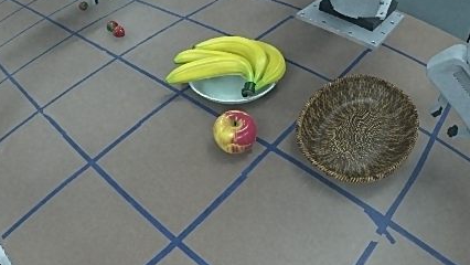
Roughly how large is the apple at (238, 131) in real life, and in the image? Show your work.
Physical span ≈ 7.5 cm
Endpoints: (213, 131), (257, 131)
Span in pixels = 257 − 213 = 44 px
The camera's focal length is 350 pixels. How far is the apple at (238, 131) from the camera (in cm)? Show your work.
Depth = focal length × physical span / span in pixels = 350 × 7.5 / 44 = 59.7 cm
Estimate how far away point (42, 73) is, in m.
0.845
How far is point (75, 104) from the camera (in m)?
0.749
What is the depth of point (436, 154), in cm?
59.8
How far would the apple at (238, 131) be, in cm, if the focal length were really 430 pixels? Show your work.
Depth = focal length × physical span / span in pixels = 430 × 7.5 / 44 = 73.3 cm
